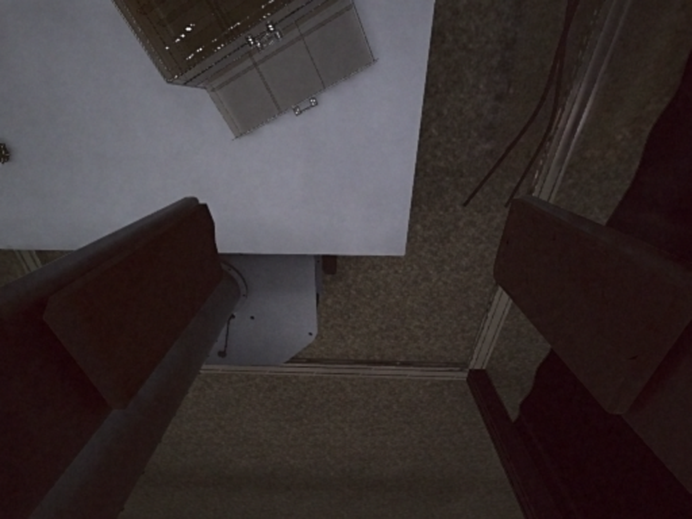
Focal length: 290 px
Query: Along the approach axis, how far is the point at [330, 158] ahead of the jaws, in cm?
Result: approx. 39.2 cm
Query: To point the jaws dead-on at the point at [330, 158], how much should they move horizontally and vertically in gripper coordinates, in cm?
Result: 3.2 cm to the left; 3.3 cm down
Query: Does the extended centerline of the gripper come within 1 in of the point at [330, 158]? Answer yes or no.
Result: no
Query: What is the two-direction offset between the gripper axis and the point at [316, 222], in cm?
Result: 5.7 cm to the left; 13.7 cm down
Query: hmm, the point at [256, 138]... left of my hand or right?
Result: left
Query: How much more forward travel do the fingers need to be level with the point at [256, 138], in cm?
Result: approx. 39.2 cm
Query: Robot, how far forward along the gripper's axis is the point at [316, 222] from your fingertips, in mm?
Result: approx. 393 mm
